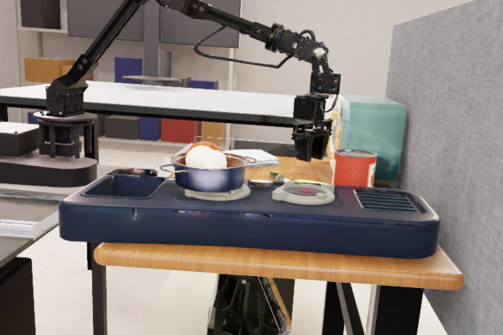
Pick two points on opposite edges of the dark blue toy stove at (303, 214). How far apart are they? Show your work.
Physical size ≈ 43.2 cm
Edge pixels: (59, 202), (440, 222)
Size in the image = √((440 - 59)² + (222 - 202)²) = 382 px
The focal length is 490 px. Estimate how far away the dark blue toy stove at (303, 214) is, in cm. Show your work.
Distance from the camera = focal length × physical size / size in the image = 490 × 43.2 / 382 = 55.4 cm
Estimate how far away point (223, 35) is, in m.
1.692
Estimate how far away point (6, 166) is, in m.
0.812
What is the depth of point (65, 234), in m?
0.547
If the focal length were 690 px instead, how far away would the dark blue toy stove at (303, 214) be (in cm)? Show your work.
Distance from the camera = focal length × physical size / size in the image = 690 × 43.2 / 382 = 78.0 cm
